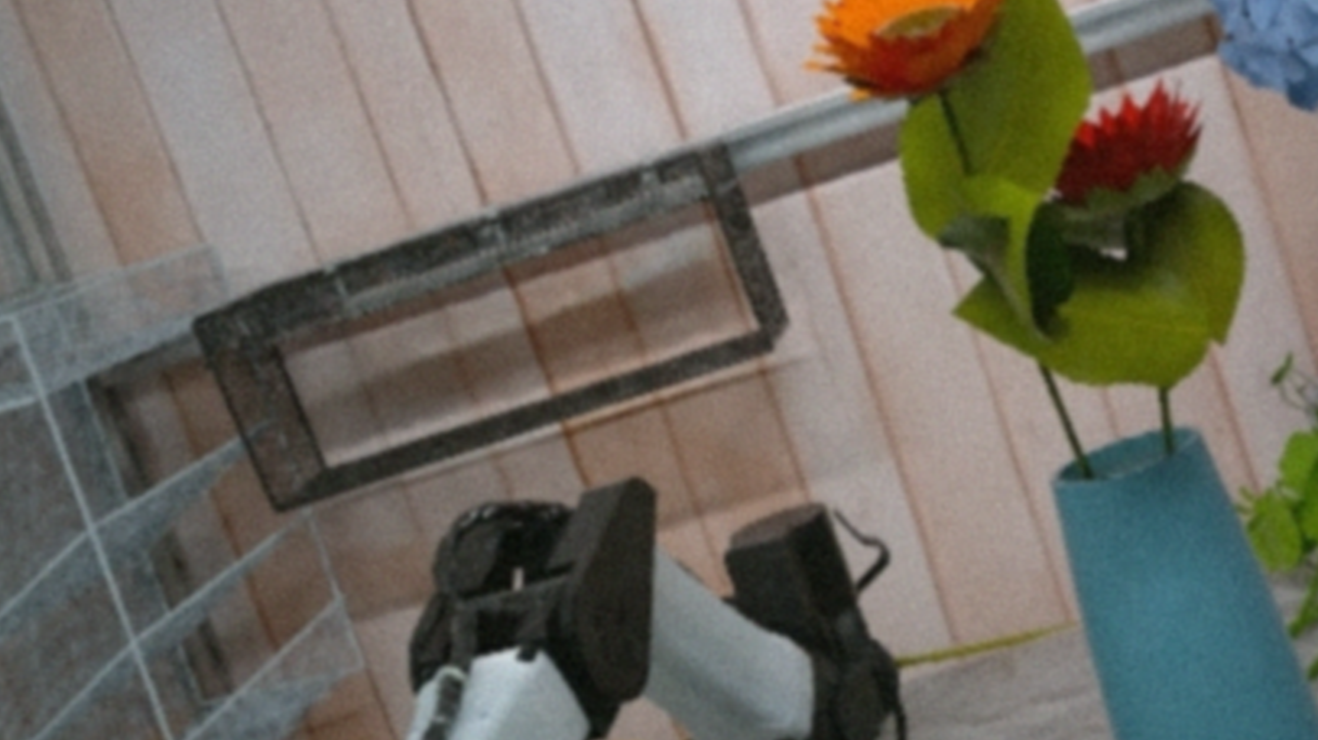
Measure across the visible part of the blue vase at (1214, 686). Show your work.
Physical size ≈ 8.6 cm
Edge pixels: (1110, 722), (1299, 658)
Apparent size = √((1299 − 1110)² + (722 − 658)²) = 200 px
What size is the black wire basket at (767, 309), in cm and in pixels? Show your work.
Physical size ≈ 34.6 cm
Edge pixels: (231, 414), (759, 241)
Apparent size = √((759 − 231)² + (414 − 241)²) = 556 px
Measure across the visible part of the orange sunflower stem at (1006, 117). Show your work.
Physical size ≈ 9.1 cm
Edge pixels: (904, 191), (1085, 61)
Apparent size = √((1085 − 904)² + (191 − 61)²) = 223 px
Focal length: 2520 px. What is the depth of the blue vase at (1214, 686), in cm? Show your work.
Distance = focal length × physical size / apparent size = 2520 × 8.6 / 200 = 108.4 cm
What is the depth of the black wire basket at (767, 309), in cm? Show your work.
Distance = focal length × physical size / apparent size = 2520 × 34.6 / 556 = 156.8 cm
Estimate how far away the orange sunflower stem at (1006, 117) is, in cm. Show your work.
Distance = focal length × physical size / apparent size = 2520 × 9.1 / 223 = 102.8 cm
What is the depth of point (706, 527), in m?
1.70
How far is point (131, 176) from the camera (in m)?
1.66
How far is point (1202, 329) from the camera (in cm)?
102.3
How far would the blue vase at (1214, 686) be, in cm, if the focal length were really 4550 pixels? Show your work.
Distance = focal length × physical size / apparent size = 4550 × 8.6 / 200 = 195.7 cm
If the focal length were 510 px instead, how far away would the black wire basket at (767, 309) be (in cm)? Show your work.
Distance = focal length × physical size / apparent size = 510 × 34.6 / 556 = 31.7 cm
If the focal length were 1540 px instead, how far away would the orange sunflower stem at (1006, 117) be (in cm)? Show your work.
Distance = focal length × physical size / apparent size = 1540 × 9.1 / 223 = 62.8 cm
